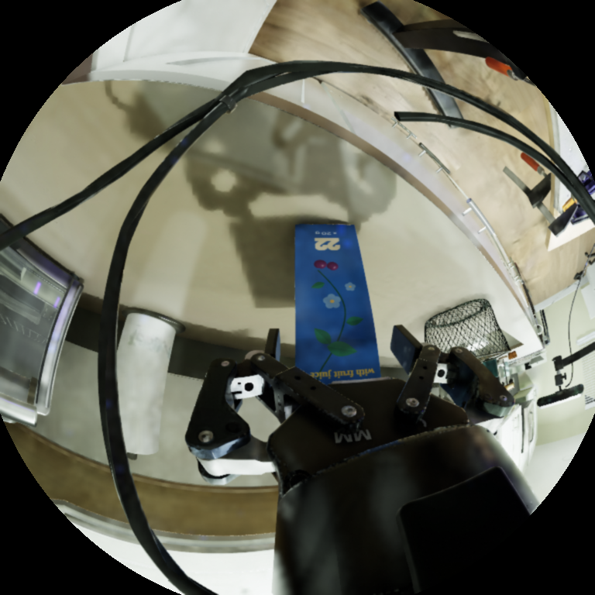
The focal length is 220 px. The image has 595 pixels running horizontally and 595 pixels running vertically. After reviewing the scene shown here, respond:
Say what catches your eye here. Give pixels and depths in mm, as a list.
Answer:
- paper towel holder (125, 311): 395 mm

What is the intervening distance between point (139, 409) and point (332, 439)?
439mm

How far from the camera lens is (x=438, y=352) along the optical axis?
108 millimetres

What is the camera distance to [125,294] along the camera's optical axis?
0.342 meters

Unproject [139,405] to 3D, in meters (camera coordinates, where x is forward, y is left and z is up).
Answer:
(0.314, 0.309, -0.210)

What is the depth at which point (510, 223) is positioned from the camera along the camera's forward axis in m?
1.070

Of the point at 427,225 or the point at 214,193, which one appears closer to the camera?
the point at 214,193

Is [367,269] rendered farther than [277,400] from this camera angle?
Yes

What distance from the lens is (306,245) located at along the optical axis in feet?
0.607

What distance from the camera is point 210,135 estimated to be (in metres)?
0.119

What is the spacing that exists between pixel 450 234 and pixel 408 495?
0.246 meters

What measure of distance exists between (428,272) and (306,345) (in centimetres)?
21.3

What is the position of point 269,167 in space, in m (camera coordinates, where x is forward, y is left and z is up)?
(0.148, 0.022, 0.100)

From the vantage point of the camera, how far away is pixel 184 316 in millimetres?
423

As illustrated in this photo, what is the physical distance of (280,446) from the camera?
2.40 inches

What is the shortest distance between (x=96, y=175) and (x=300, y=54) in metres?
0.934

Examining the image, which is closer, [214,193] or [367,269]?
[214,193]

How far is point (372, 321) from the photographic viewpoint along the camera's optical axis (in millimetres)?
149
